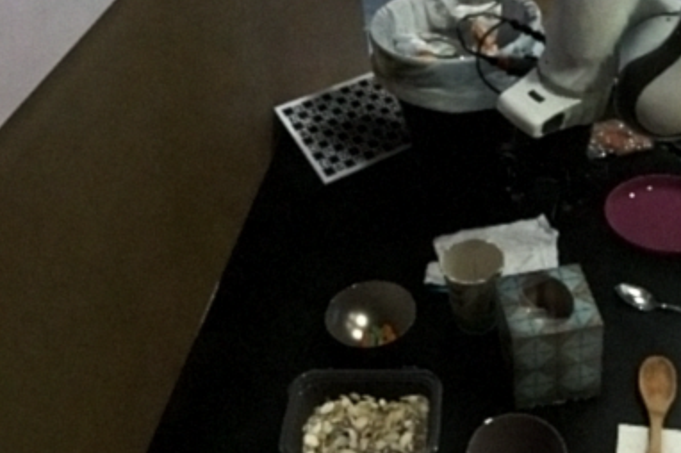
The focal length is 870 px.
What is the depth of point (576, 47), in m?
0.914
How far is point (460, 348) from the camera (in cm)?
119.0
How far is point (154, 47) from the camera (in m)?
1.132
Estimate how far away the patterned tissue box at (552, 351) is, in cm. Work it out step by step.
Actual size ≈ 16.8 cm
Opposite edges: (539, 269), (561, 400)
Size in the image = √((561 − 539)² + (400 − 269)²) = 133 px
Depth = focal length × actual size / size in the image = 870 × 16.8 / 133 = 109.9 cm
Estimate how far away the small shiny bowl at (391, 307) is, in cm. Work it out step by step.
Actual size ≈ 12.2 cm
Opposite edges: (326, 320), (414, 320)
Size in the image = 414 − 326 = 88 px
Depth = focal length × actual size / size in the image = 870 × 12.2 / 88 = 120.6 cm
